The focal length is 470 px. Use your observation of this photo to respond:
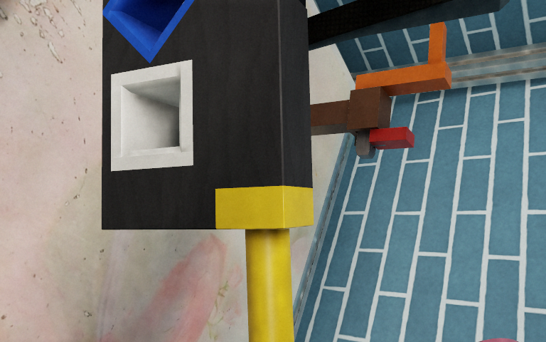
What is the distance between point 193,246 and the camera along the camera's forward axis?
1.482 feet

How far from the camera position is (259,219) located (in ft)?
0.292

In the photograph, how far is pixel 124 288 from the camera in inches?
15.10

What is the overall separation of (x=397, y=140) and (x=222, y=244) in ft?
0.671

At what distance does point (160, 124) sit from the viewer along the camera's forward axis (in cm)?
11.5

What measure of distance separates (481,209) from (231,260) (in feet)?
1.108

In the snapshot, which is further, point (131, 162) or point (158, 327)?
point (158, 327)

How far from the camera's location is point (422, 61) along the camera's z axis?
2.541 feet

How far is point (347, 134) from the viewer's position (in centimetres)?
77.3

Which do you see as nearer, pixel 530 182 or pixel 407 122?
pixel 530 182

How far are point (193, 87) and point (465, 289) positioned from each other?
1.782 ft

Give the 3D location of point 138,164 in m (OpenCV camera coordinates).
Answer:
(-0.029, -0.001, 0.102)

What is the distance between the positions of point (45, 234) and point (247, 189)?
0.945 feet

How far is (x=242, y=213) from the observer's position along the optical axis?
9.1 centimetres

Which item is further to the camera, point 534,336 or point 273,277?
point 534,336

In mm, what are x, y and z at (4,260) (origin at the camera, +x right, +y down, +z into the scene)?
(-175, 58, 307)

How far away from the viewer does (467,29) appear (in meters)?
0.699
